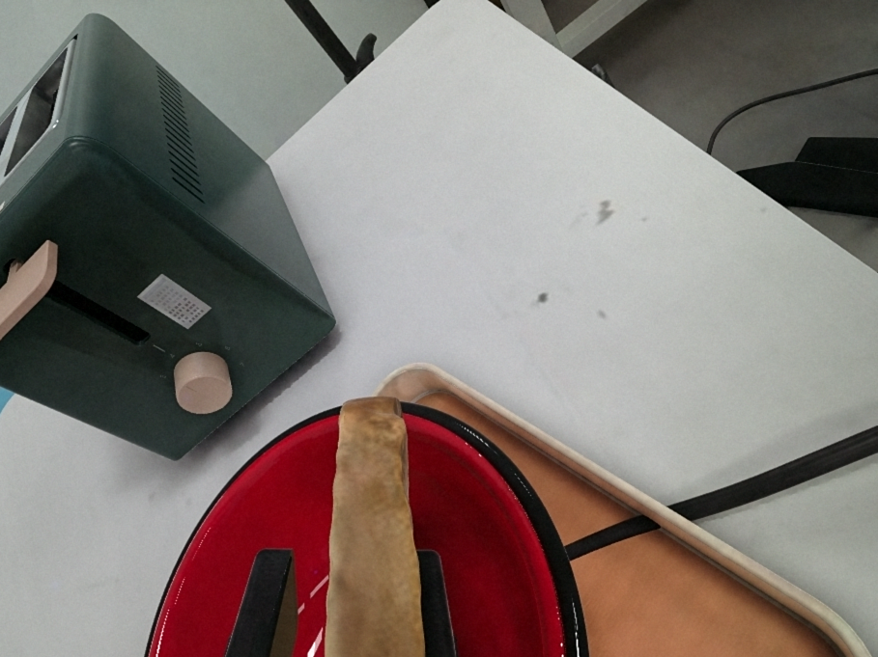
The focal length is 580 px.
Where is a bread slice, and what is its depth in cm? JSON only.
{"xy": [379, 642], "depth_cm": 9.0}
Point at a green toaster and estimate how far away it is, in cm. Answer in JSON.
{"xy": [118, 254], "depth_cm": 24.9}
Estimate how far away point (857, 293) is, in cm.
18.5
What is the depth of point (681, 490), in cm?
19.0
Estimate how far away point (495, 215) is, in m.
0.300
